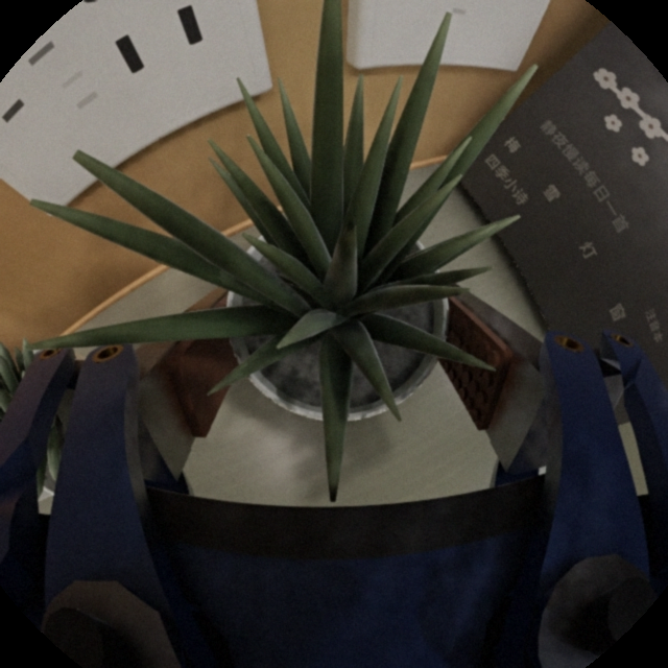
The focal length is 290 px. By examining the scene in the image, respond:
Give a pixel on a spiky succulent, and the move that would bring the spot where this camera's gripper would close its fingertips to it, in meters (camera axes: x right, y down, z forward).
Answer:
(342,276), offset (0.000, 0.006, -0.074)

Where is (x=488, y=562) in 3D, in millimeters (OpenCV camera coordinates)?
(12, 18, 15)

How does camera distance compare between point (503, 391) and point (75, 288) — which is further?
point (75, 288)

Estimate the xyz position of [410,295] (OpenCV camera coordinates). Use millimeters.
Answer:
(8, -4, 30)

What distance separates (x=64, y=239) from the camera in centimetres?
7.7

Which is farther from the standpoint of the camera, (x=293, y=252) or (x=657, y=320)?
(x=657, y=320)

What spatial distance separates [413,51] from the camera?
0.06 metres

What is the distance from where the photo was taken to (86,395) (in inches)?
1.06

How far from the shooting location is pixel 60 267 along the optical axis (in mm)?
86

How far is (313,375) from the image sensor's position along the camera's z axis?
71 millimetres

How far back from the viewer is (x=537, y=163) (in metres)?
0.10

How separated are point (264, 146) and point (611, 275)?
0.472 feet

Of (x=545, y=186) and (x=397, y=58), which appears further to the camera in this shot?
(x=545, y=186)

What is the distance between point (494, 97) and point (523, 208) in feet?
0.22

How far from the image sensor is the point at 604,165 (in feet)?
0.23

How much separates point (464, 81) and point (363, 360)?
144 mm

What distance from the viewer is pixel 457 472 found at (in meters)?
0.11
